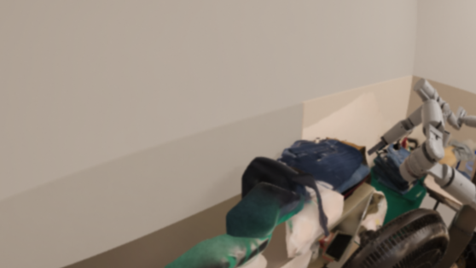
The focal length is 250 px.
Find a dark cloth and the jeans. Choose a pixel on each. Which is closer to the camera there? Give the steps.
Dark cloth: pixel (282, 202), depth ≈ 55.7 cm
Jeans: pixel (333, 155), depth ≈ 82.8 cm
Comparison: 55.7 < 82.8
Answer: dark cloth
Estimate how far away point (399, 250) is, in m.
0.51
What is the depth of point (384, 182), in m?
1.45
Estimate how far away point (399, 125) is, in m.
0.72
